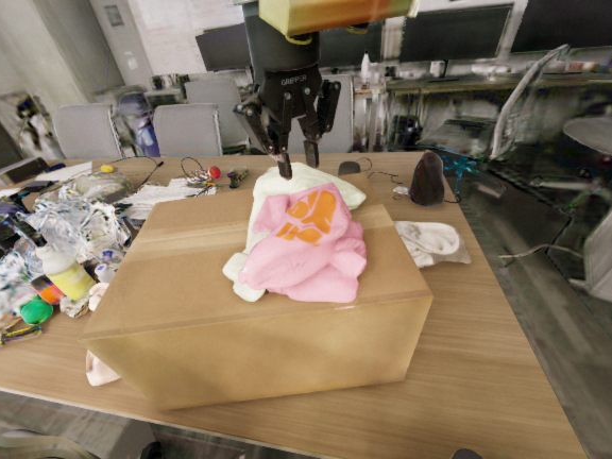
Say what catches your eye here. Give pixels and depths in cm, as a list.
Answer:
- dark curved speaker (422, 183): 88.1 cm
- spray bottle (57, 268): 63.3 cm
- pink shirt (308, 234): 33.5 cm
- cardboard box (203, 327): 33.2 cm
- crumpled plastic bag (106, 221): 85.0 cm

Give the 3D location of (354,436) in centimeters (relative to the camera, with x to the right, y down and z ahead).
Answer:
(7.9, 34.1, 43.9)

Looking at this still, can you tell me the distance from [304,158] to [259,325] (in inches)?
42.43

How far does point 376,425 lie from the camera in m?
0.45

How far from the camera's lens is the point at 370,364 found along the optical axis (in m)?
0.45

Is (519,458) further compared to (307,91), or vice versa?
(519,458)

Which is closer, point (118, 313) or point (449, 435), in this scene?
point (118, 313)

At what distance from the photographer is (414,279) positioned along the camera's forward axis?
0.36m

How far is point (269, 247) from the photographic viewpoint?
30.8 centimetres

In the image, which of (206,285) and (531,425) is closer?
(206,285)

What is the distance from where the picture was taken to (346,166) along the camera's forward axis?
101.0 centimetres

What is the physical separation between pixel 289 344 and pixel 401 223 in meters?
0.58

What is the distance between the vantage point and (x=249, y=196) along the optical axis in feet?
1.86

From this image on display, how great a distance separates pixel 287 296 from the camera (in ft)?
1.16

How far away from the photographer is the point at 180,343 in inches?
13.76

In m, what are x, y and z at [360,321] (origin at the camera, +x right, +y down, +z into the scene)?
(0.073, 0.124, 0.358)

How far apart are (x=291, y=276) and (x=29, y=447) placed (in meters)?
0.35

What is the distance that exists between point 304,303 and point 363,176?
1.155 feet
